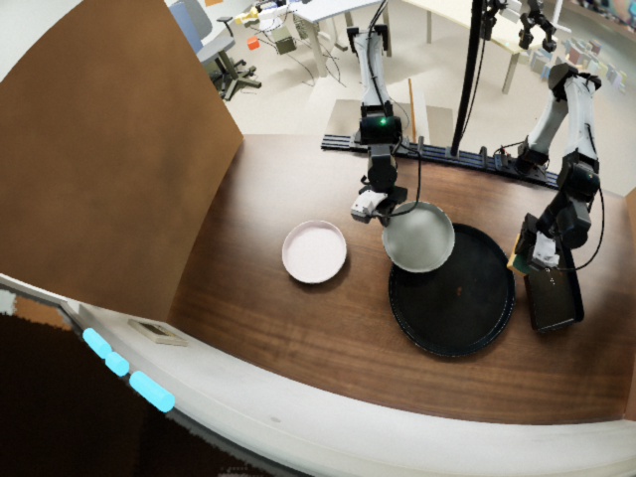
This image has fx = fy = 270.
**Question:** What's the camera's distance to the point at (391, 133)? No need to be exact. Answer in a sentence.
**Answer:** Looking through the camera, the point at (391, 133) is about 51 centimeters away.

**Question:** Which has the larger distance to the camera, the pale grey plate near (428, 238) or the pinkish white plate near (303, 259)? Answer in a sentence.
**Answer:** Given the pale grey plate near (428, 238) and the pinkish white plate near (303, 259), the farther one from the lens is the pinkish white plate.

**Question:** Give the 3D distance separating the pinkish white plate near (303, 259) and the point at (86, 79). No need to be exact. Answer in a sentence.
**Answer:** A straight line from the pinkish white plate near (303, 259) to the point at (86, 79) would be 75 centimeters long.

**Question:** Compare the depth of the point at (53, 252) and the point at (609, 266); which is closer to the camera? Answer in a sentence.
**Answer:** Comparing how far the point at (53, 252) and the point at (609, 266) are from the camera, the nearer is the point at (53, 252).

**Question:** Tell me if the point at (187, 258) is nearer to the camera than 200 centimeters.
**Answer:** Yes

